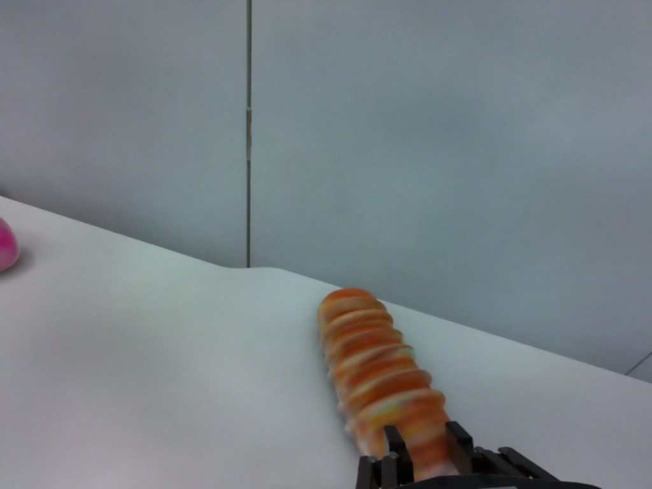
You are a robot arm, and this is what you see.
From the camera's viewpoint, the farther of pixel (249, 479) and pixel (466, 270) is pixel (466, 270).
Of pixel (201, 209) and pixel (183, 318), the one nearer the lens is pixel (183, 318).
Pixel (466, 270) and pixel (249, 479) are 22.8 cm apart.
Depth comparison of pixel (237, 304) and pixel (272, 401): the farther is pixel (237, 304).
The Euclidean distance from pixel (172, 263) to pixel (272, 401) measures 18.4 cm.
